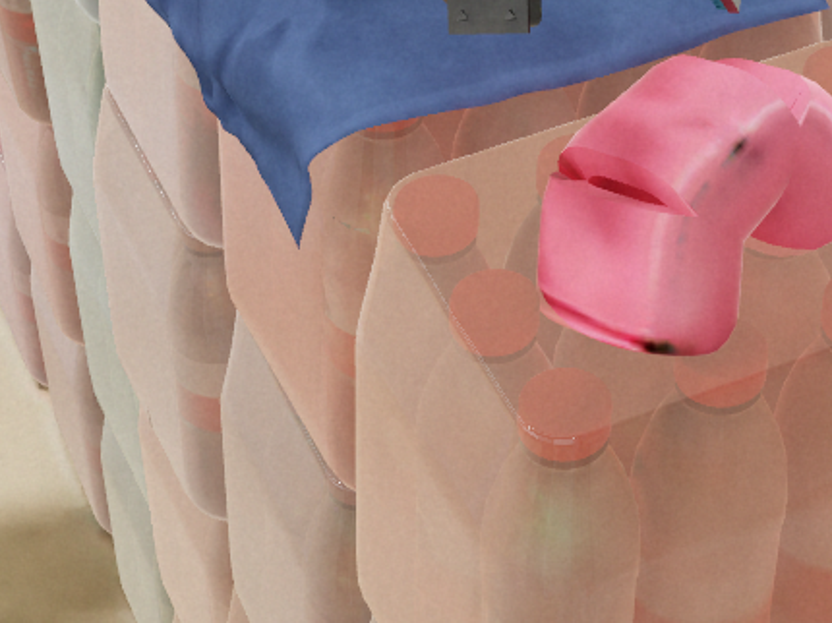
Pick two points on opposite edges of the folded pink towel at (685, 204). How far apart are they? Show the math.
Actual span ~ 12.9 cm
Edges: (562, 319), (817, 83)
Span in pixels = sqrt((817 - 562)**2 + (319 - 83)**2) = 347 px
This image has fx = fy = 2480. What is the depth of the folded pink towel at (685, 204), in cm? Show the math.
Distance from the camera = focal length * actual span / span in pixels = 2480 * 12.9 / 347 = 92.2 cm
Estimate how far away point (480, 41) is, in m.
1.011
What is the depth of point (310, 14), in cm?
104.3
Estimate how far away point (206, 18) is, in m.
1.087
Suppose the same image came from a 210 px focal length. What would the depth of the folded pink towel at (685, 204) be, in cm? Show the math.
Distance from the camera = focal length * actual span / span in pixels = 210 * 12.9 / 347 = 7.8 cm
